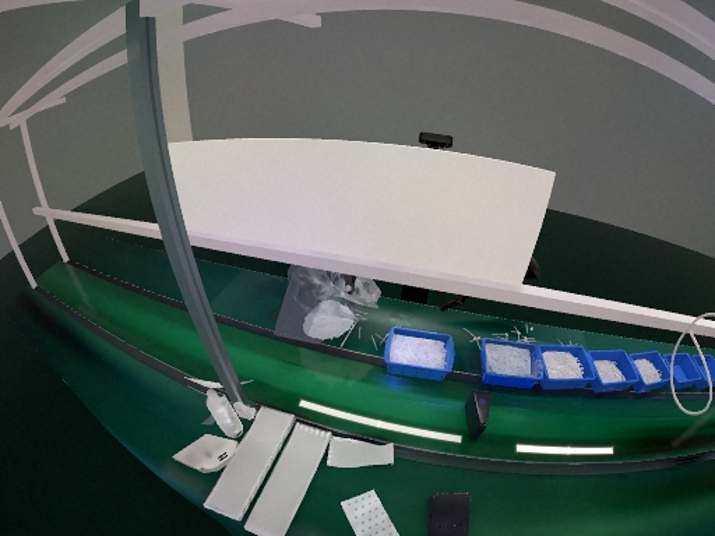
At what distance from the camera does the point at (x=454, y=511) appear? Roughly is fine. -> 0.64 m
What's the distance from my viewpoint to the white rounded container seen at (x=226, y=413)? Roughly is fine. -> 0.79 m
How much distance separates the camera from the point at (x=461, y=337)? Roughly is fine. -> 1.25 m
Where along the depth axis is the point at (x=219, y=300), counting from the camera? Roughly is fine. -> 1.42 m
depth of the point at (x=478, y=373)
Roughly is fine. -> 1.09 m
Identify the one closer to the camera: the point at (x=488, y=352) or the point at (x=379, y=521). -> the point at (x=379, y=521)
